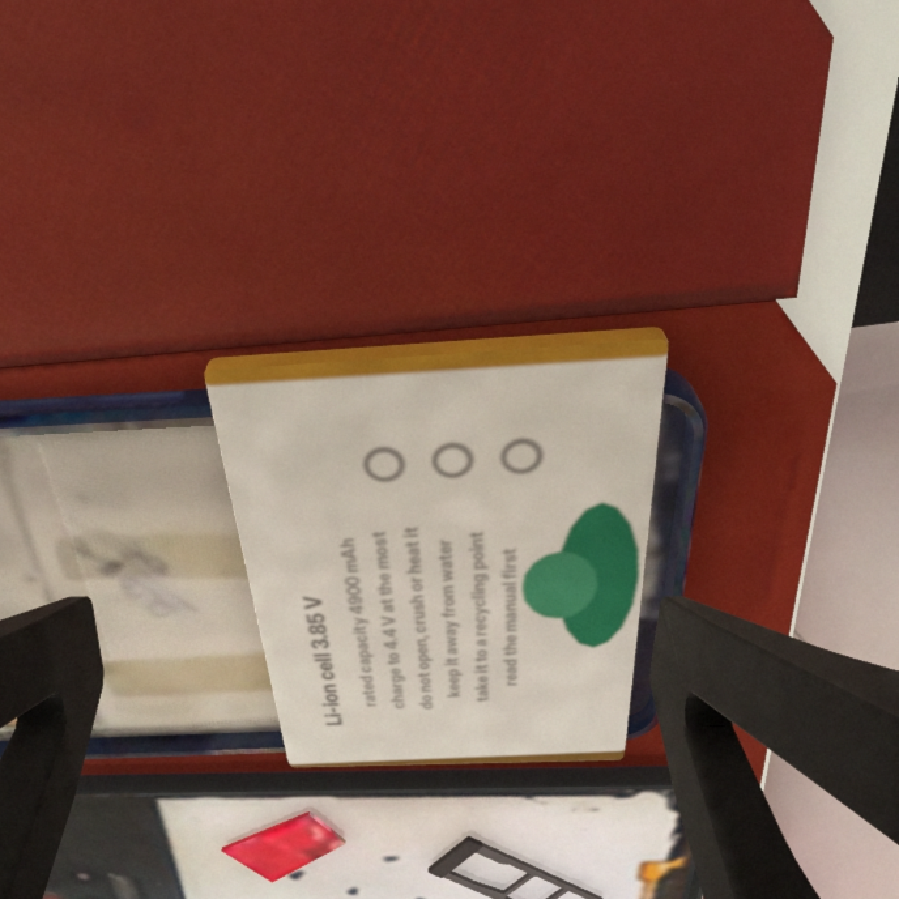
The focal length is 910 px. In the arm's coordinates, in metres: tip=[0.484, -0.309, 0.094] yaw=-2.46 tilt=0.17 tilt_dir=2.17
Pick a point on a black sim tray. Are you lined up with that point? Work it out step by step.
Black sim tray: at (467, 849)
Where the gripper would land: (380, 552)
Error right in the image ≈ 0.018 m
Error up in the image ≈ -0.089 m
Image right, in the arm's axes = (cos(yaw), sin(yaw)) = (cos(-2.46), sin(-2.46)) = (-0.777, -0.630)
Image up, in the arm's axes = (-sin(yaw), cos(yaw)) = (0.630, -0.777)
Move = error right × image right + error up × image up = 0.018 × (-0.777, -0.630) + (-0.089) × (0.630, -0.777) = (-0.070, 0.058) m
New position = tip + move = (0.484, -0.309) + (-0.070, 0.058) = (0.414, -0.251) m
Distance to move = √((-0.070)² + 0.058²) = 0.091 m
Lined up (within 0.02 m)? 0.091 ≥ 0.02, so no
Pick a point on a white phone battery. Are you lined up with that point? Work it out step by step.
White phone battery: at (407, 493)
Where the gripper would land: (380, 552)
Error right in the image ≈ 0.004 m
Error up in the image ≈ 0.011 m
Image right, in the arm's axes = (cos(yaw), sin(yaw)) = (cos(-2.46), sin(-2.46)) = (-0.777, -0.630)
Image up, in the arm's axes = (-sin(yaw), cos(yaw)) = (0.630, -0.777)
Move = error right × image right + error up × image up = 0.004 × (-0.777, -0.630) + 0.011 × (0.630, -0.777) = (0.004, -0.011) m
New position = tip + move = (0.484, -0.309) + (0.004, -0.011) = (0.488, -0.320) m
Distance to move = √(0.004² + (-0.011)²) = 0.012 m
Lined up (within 0.02 m)? 0.012 < 0.02, so yes
